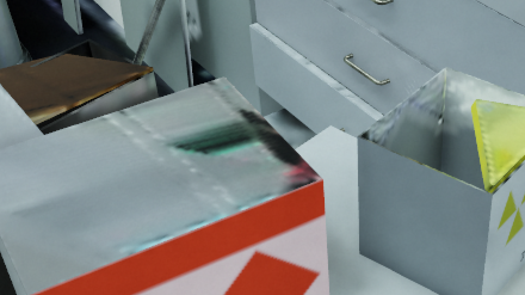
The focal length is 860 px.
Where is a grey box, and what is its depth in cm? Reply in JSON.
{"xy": [442, 166], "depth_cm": 75.3}
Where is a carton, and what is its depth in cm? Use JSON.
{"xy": [129, 257], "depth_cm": 50.3}
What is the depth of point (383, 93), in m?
1.443
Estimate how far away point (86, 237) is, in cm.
51.5
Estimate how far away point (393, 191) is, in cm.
62.7
